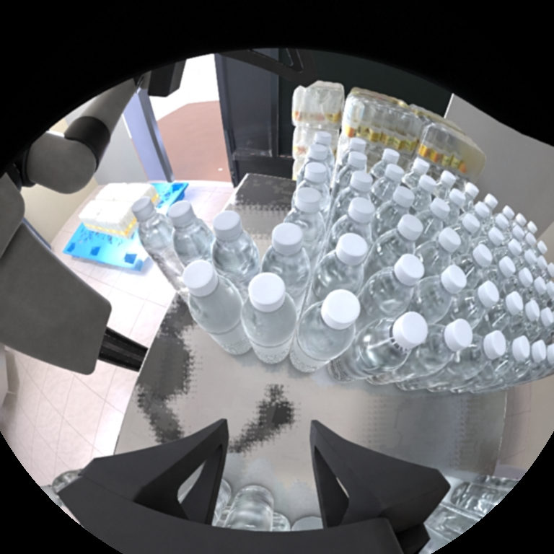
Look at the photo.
Question: Looking at this photo, what's the depth of pixel column 229, row 378, in centimeters? Round it.
Answer: It's roughly 32cm from the lens.

Question: Looking at this photo, what's the depth of pixel column 400, row 208, in centimeters? Round it.
Answer: It's roughly 24cm from the lens.

Question: Looking at this photo, what's the depth of the water bottle near column 317, row 346, in centimeters? Round it.
Answer: It's roughly 18cm from the lens.

Question: Looking at this photo, what's the depth of pixel column 365, row 230, in centimeters? Round it.
Answer: It's roughly 23cm from the lens.

Question: Looking at this photo, what's the depth of pixel column 162, row 251, in centimeters? Round it.
Answer: It's roughly 26cm from the lens.

